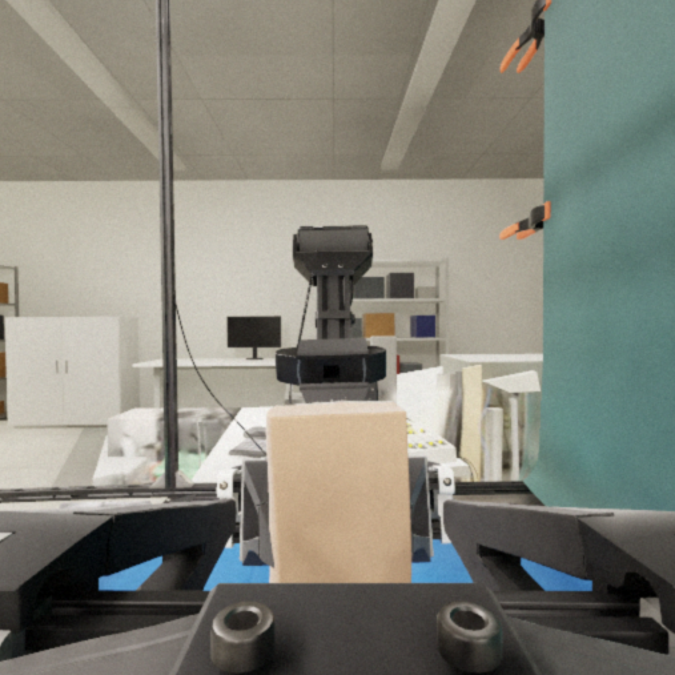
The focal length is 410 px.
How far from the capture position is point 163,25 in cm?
77.5

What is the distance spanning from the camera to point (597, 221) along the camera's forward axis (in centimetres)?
63.2

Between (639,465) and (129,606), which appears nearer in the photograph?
(129,606)

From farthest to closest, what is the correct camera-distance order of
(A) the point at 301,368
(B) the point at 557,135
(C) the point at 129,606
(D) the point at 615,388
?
1. (B) the point at 557,135
2. (D) the point at 615,388
3. (A) the point at 301,368
4. (C) the point at 129,606

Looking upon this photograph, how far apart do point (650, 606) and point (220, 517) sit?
0.111m

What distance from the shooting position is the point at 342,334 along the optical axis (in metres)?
0.472

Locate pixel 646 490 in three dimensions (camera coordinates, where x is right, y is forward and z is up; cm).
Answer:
(39.7, 53.2, -19.7)

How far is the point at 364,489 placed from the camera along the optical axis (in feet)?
0.560

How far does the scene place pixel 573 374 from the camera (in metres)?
0.697

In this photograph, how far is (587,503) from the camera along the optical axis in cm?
63.4

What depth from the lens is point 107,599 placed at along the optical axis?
0.223 feet

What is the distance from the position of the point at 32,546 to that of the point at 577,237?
78.7cm

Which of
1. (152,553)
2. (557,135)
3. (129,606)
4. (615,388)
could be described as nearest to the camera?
(129,606)

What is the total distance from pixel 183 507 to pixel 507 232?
0.973m

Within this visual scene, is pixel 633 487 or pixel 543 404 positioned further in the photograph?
pixel 543 404

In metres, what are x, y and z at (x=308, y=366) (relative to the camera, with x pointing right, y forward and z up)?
(-0.023, 0.326, -0.023)

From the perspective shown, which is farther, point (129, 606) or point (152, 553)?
point (152, 553)

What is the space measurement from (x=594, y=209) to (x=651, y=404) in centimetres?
30.4

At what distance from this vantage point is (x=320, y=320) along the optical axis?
0.474 m

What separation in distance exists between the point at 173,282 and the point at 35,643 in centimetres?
79.4

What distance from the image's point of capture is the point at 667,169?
19.65 inches

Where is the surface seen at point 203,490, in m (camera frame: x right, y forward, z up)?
(-0.260, 0.795, -0.296)

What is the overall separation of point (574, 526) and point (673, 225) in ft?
1.871
